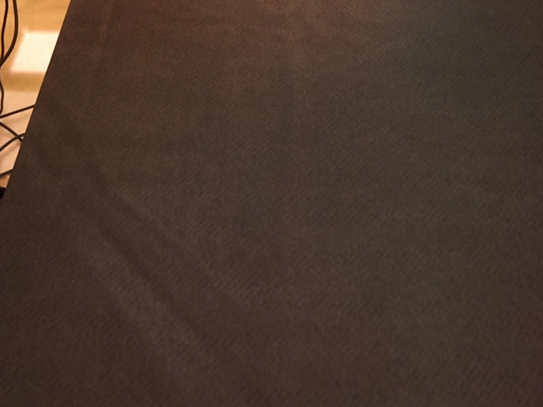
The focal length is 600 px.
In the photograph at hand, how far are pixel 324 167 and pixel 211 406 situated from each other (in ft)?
0.209

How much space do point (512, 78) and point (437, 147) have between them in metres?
0.035

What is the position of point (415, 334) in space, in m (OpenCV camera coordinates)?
(0.030, 0.027, 0.124)

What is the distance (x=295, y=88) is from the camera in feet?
0.541

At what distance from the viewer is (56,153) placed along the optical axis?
15.1 cm

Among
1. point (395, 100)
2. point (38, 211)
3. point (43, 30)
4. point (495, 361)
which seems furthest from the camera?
point (43, 30)

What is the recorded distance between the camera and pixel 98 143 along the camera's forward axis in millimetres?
153

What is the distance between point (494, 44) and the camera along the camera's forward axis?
0.175m

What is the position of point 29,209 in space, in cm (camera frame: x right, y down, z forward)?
(-5.7, 0.1, 14.2)

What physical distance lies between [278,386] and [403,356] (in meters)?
0.026

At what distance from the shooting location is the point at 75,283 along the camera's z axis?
130mm

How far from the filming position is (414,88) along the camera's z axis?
0.541 ft

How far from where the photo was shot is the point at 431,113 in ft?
0.523

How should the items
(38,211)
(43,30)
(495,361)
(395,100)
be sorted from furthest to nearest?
(43,30)
(395,100)
(38,211)
(495,361)

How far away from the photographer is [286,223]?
139 mm

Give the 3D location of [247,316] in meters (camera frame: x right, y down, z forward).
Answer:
(-0.005, 0.024, 0.126)

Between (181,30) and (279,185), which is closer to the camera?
(279,185)

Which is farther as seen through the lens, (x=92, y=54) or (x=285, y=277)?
(x=92, y=54)

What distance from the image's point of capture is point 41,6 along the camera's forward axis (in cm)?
160.7

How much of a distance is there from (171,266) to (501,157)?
8.5cm

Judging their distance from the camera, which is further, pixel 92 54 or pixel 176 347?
pixel 92 54

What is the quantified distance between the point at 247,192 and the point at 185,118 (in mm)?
29

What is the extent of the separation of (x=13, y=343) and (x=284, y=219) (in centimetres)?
6.3
